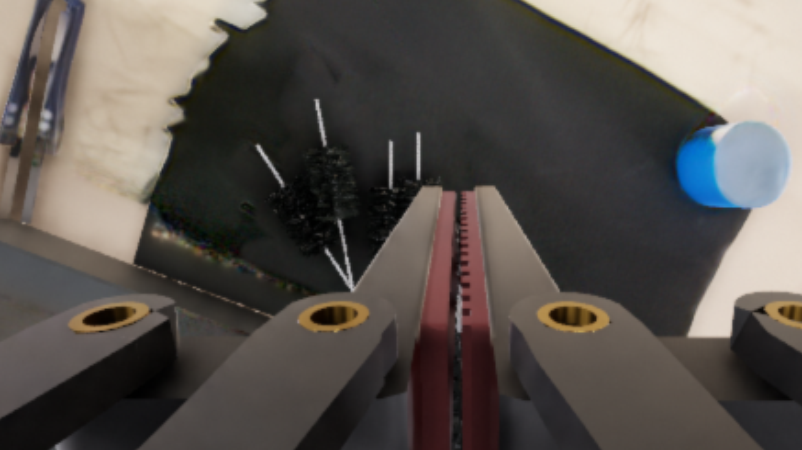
**Question:** How far is the blue thread snips near (54, 111) from the end effector fingertips?
**Answer:** 10.3 inches.

**Question:** Could you work out how far sideways the hand needs to shift to line up with the short blue cylinder near (707, 158)?
**Answer:** 5.5 inches to the right.

**Question:** How far does the finished brush near (382, 230) sit from the gripper fingertips?
**Answer:** 6.9 inches.

**Question:** Does the small bottle brush near (301, 206) appear on the right-hand side relative to the gripper?
**Answer:** No.

**Question:** How much does the wrist need to advance for the fingertips to be even with the short blue cylinder near (707, 158)?
**Answer:** 7.5 inches.

